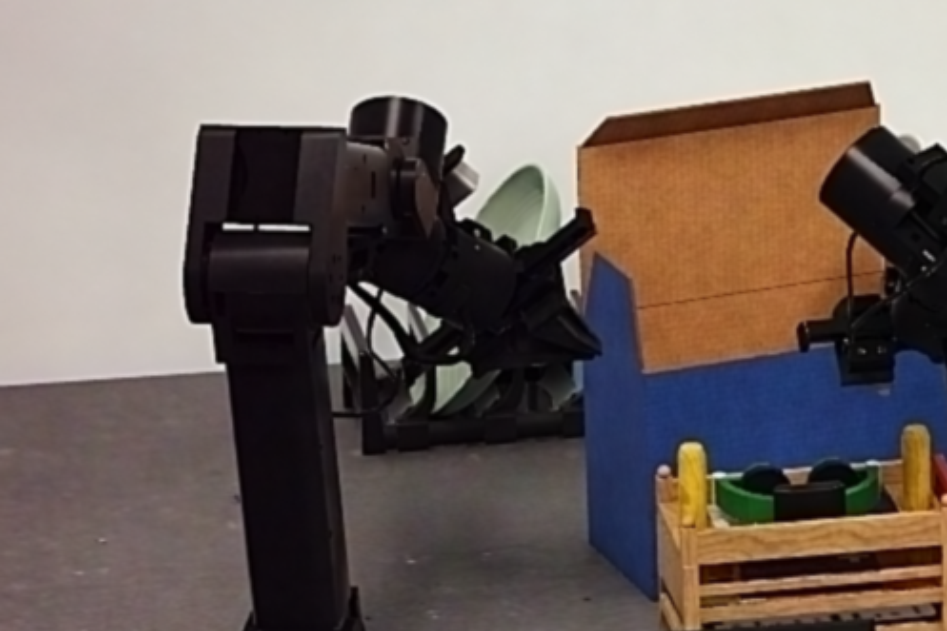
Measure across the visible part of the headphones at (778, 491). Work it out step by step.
Actual size ≈ 10.8 cm
Opposite edges: (713, 497), (880, 484)
Size in the image = √((880 − 713)² + (497 − 484)²) = 168 px
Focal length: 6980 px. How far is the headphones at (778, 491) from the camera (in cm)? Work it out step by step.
Distance = focal length × actual size ÷ size in the image = 6980 × 10.8 ÷ 168 = 448.7 cm
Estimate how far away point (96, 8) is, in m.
4.96
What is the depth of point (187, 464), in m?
4.87
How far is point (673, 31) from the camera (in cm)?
503.5
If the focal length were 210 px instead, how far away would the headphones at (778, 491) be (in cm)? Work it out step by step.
Distance = focal length × actual size ÷ size in the image = 210 × 10.8 ÷ 168 = 13.5 cm
